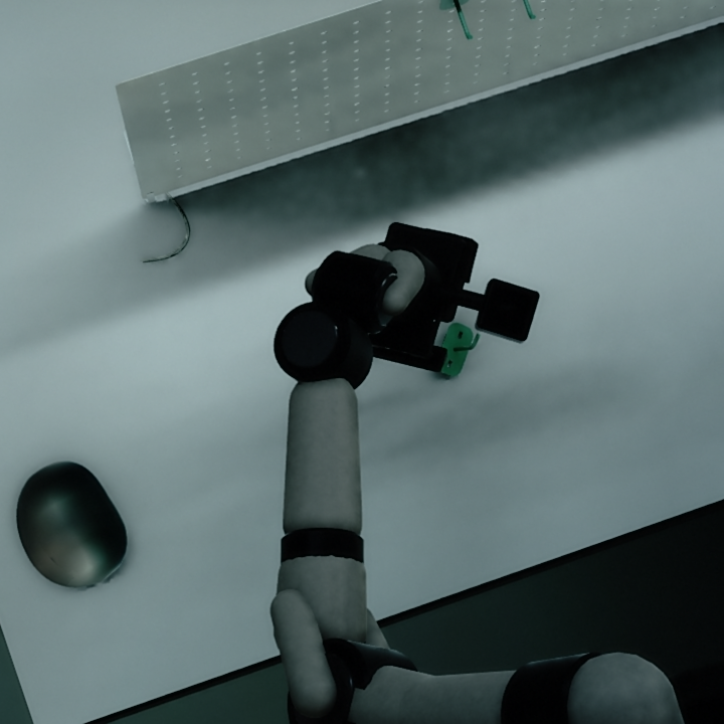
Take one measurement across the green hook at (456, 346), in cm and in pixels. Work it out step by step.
Actual span: about 4.4 cm
Endpoints: (444, 372), (466, 326)
Span in the image = sqrt((466 - 444)^2 + (372 - 326)^2) = 51 px
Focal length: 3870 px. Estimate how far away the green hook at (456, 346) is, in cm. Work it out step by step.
Depth = focal length * actual span / span in the image = 3870 * 4.4 / 51 = 333.9 cm
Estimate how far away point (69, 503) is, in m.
3.21
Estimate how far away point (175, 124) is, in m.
3.08
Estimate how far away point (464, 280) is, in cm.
312.7
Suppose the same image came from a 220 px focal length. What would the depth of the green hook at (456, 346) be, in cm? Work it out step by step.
Depth = focal length * actual span / span in the image = 220 * 4.4 / 51 = 19.0 cm
